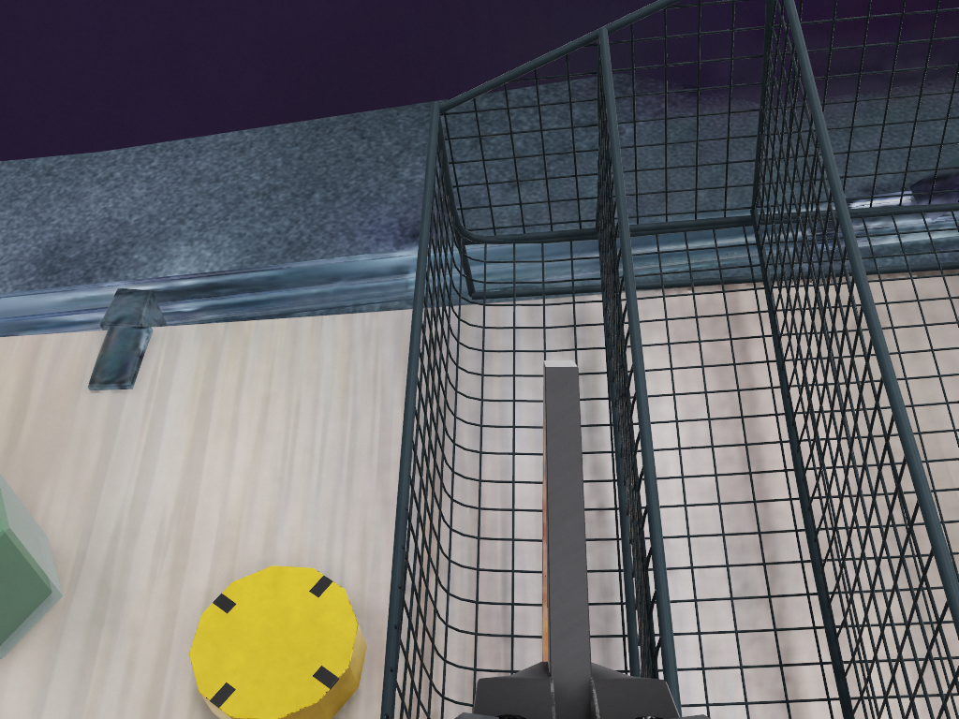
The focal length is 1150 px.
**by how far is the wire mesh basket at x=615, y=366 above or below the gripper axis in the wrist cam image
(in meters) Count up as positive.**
0.055

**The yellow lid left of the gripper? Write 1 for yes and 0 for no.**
1

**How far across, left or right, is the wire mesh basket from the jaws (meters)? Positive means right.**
0.023

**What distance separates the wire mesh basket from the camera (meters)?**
0.402

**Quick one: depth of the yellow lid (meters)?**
0.414

